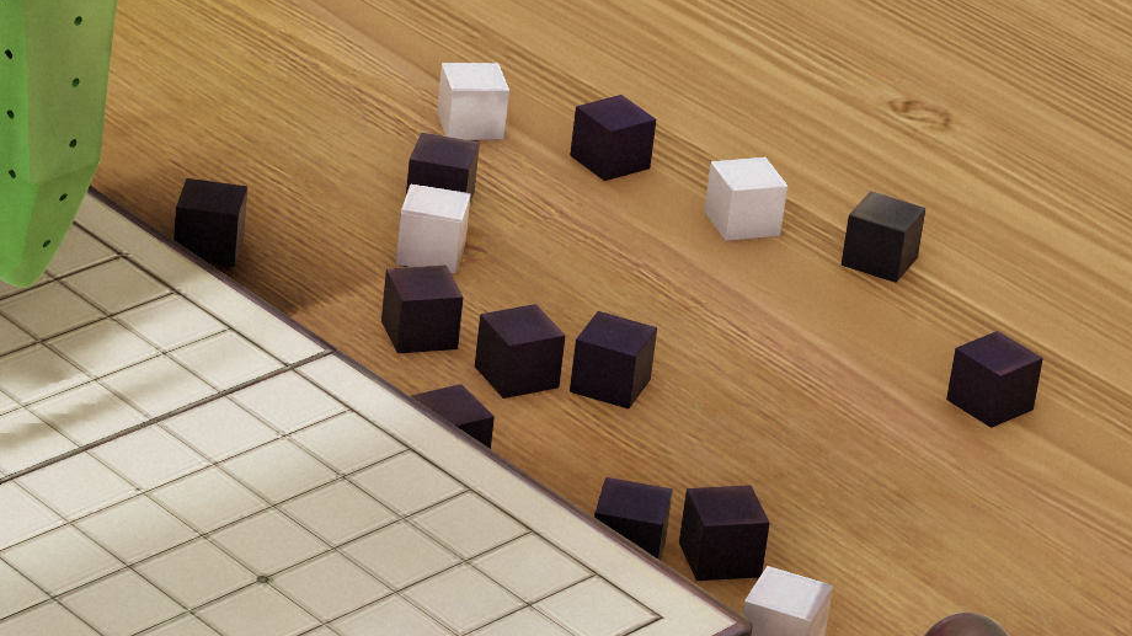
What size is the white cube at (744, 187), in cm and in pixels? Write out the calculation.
Actual size: about 1.5 cm
Edge pixels: (742, 158), (748, 238)
Apparent size = sqrt((748 - 742)^2 + (238 - 158)^2) = 80 px
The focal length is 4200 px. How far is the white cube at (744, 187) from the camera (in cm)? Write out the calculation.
Distance = focal length * actual size / apparent size = 4200 * 1.5 / 80 = 78.8 cm
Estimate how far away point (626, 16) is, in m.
0.827
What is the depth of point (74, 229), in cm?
69.9
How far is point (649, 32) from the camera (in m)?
0.822
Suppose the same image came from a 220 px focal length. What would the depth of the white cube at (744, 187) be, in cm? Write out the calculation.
Distance = focal length * actual size / apparent size = 220 * 1.5 / 80 = 4.1 cm
